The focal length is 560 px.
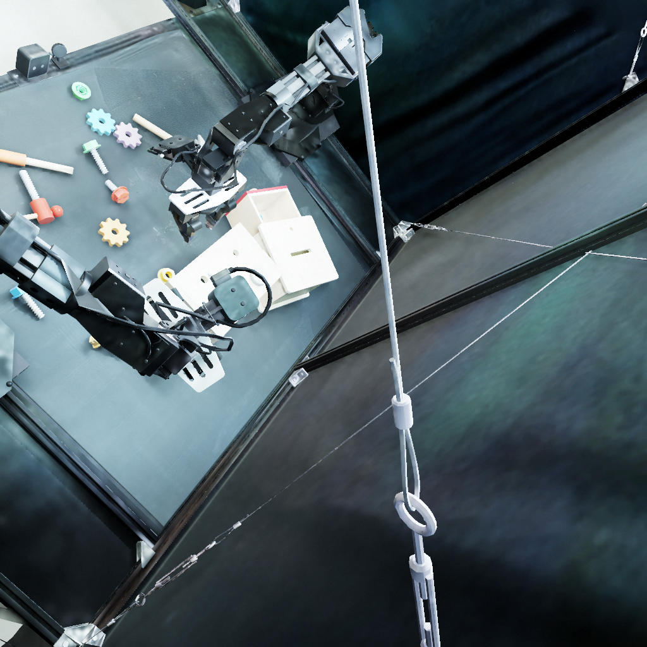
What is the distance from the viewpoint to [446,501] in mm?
510

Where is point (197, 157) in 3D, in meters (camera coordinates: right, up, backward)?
(-0.197, 0.260, -0.881)

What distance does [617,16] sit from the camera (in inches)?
41.66

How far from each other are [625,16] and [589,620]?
111.6cm

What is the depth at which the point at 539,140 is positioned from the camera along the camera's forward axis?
1266 mm

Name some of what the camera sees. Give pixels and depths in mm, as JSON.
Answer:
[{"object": "orange screwdriver", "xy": [4, 156], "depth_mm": 922}, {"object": "toy gear", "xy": [119, 236], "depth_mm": 1015}, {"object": "light blue gear", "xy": [107, 130], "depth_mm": 1072}, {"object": "red toy vice screw", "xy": [47, 215], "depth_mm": 928}]

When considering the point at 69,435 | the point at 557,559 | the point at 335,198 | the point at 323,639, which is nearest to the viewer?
the point at 557,559

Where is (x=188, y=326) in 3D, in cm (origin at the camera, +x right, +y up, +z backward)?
(-15.8, -0.3, -66.1)

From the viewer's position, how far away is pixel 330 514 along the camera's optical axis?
2.073ft

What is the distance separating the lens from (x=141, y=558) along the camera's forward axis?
0.854 meters

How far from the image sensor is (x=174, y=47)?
126.7 cm

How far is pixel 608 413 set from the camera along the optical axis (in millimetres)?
460

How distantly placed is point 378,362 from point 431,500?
0.407 metres

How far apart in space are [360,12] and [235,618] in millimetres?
949

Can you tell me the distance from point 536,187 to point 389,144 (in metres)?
0.454

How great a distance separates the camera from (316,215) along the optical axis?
138.0 centimetres

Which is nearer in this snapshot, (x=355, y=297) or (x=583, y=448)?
(x=583, y=448)

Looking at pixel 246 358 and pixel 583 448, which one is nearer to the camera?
pixel 583 448
